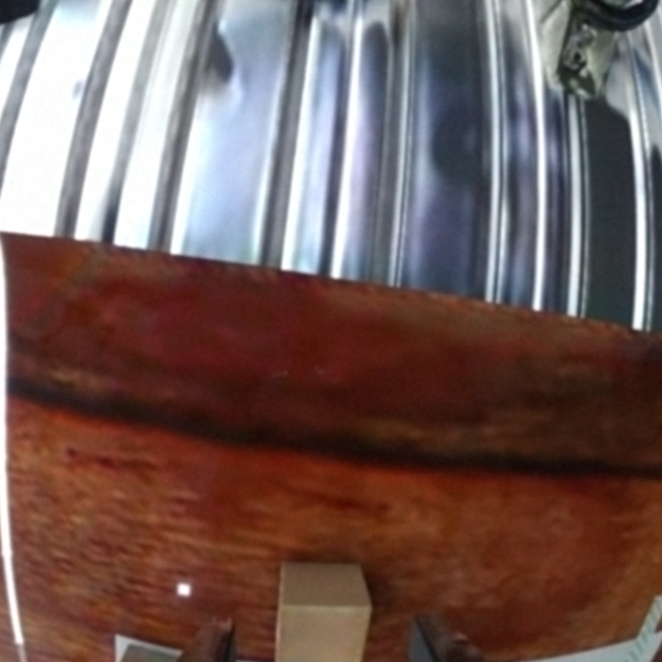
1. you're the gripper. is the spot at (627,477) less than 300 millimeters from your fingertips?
yes
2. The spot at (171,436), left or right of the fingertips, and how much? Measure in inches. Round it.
Probably 2 inches to the left.
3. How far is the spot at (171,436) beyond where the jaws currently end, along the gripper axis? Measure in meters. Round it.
Still 0.03 meters.
